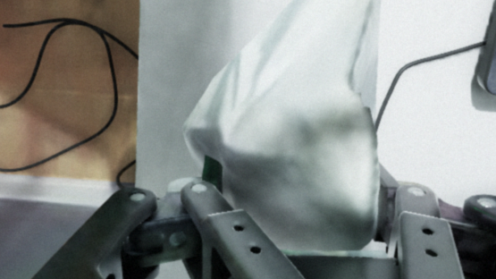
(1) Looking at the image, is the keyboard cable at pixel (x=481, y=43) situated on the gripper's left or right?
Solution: Right
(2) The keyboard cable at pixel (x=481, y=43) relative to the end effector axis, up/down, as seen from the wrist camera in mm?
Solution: 37 millimeters up
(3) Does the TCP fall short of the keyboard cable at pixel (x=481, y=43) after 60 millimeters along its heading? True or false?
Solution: True
